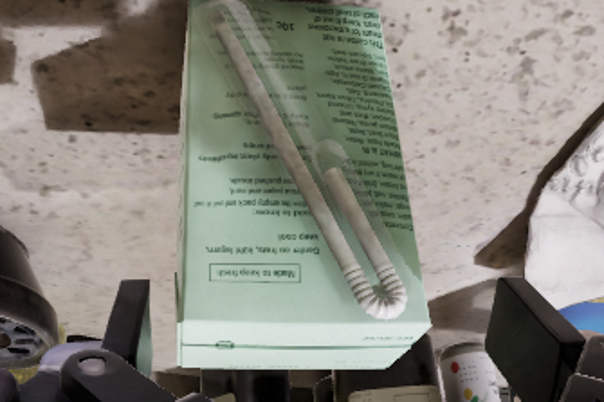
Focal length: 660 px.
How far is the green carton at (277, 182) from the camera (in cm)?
17.9
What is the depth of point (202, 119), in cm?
18.1
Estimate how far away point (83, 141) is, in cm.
27.2
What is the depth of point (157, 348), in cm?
50.0
